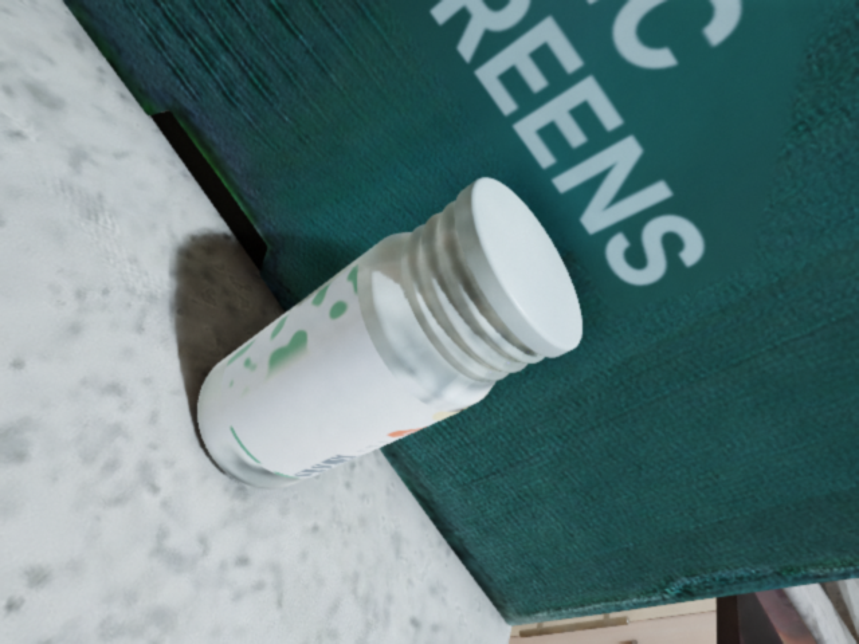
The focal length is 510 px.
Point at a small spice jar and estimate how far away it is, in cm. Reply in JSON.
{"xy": [377, 383], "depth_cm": 10.7}
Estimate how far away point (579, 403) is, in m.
0.154
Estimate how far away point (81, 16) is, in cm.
17.2
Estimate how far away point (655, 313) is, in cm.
13.5
